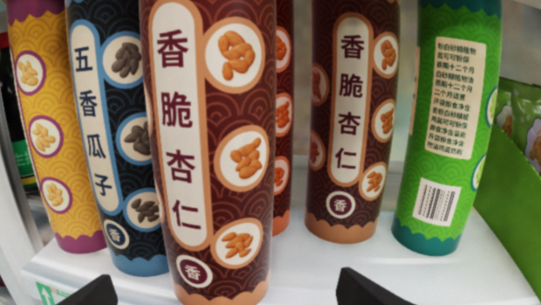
<question>Along the tool's pointing axis, how far past the tip is the snack can located at 209,122? (Unit: centimetres) Format: JSON</question>
<answer>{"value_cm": 4.6}</answer>
<question>The green crisp can located at 459,135: nearer than 41 centimeters to the end effector's fingertips? Format: JSON</question>
<answer>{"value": true}</answer>
<question>Suppose you drive the end effector forward by 5.7 centimeters. Would you still come up short of the spot at pixel 407,237? Format: JSON</question>
<answer>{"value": true}</answer>
<question>Please estimate the fingertips' distance from the spot at pixel 445,226. (Unit: centimetres) Format: JSON</question>
<answer>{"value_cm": 18.9}</answer>
<question>Q: lateral offset of the snack can located at 209,122 from the end effector's fingertips. (Unit: centimetres) Format: JSON Count left as positive.</question>
<answer>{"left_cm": 0.6}</answer>
<question>The gripper needs to line up with the spot at pixel 407,237; what side-to-side move does that take? (Unit: centimetres) Format: JSON Positive means left.</question>
<answer>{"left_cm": -14.7}</answer>
